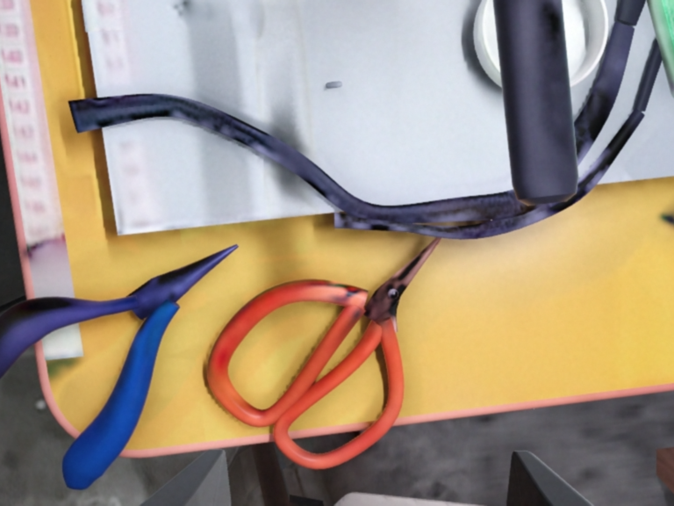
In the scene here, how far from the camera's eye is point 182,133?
253mm

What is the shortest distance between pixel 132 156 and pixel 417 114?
0.375 ft

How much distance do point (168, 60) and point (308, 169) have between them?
68mm

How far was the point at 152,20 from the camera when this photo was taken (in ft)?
0.811

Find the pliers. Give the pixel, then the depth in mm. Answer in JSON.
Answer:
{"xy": [158, 299], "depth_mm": 270}

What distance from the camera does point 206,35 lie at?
0.818ft

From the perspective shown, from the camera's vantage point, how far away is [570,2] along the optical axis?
0.836ft

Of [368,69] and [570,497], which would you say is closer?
[570,497]

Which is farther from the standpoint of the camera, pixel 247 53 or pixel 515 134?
pixel 247 53

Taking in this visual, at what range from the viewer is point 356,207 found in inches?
10.12

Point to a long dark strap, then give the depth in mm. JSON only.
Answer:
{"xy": [105, 110], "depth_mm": 247}

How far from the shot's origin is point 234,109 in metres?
0.253

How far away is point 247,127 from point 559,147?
148mm

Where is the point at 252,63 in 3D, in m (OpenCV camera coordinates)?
(-0.033, -0.074, 0.252)

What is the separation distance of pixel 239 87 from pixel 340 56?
0.137 feet

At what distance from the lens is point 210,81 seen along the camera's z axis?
9.89 inches

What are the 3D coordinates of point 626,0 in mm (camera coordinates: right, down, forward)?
(119, -104, 256)

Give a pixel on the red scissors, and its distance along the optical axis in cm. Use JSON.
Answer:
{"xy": [222, 389], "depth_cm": 27.6}

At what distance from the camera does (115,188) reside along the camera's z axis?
0.832 ft

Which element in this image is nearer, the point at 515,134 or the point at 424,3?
the point at 515,134
